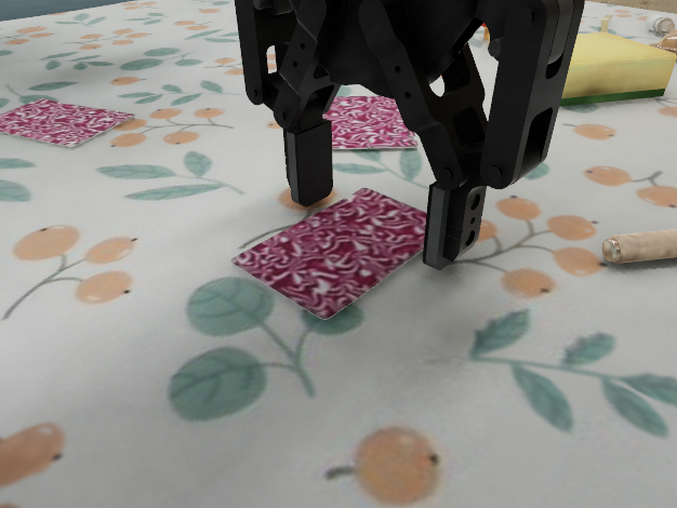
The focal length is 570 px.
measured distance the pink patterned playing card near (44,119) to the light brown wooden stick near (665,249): 37 cm
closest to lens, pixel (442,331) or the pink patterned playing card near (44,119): pixel (442,331)
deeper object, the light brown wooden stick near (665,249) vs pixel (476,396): the light brown wooden stick near (665,249)
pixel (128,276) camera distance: 23 cm
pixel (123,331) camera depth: 21 cm
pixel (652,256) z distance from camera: 23 cm
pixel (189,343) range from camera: 20 cm
